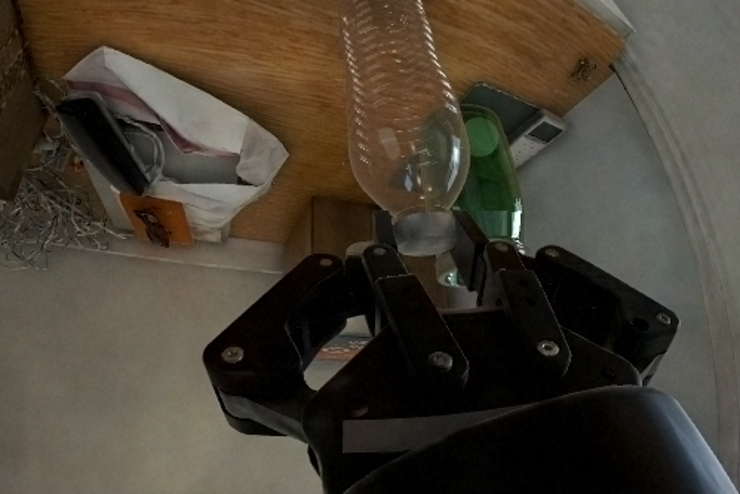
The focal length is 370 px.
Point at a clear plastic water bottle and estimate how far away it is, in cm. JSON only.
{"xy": [432, 147], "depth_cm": 15.3}
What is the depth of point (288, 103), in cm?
35.3
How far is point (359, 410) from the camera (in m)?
0.068
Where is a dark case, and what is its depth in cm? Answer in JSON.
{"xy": [74, 112], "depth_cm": 26.6}
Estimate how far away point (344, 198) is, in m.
0.544
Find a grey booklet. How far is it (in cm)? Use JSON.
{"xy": [506, 110], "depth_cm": 36.1}
